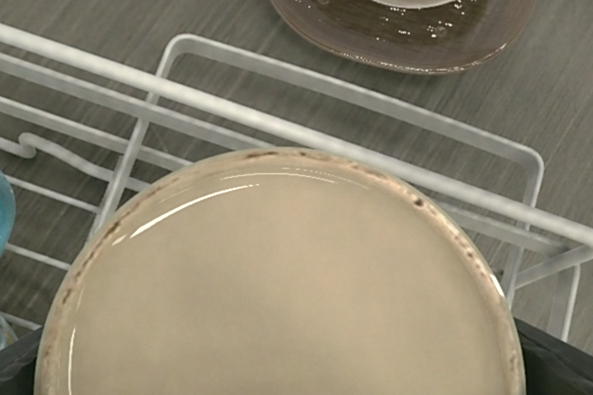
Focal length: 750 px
**Tell me the sideways offset of the white dish rack near <262, 64> relative to the end effector. Report lengths in cm. Tell me briefly.**
Looks like 0.4 centimeters left.

**What is the forward (approach-axis) distance from the jaw tips to the white dish rack near <262, 64>? Report lengths in cm. Tell me briefly.**
17.1 centimeters.

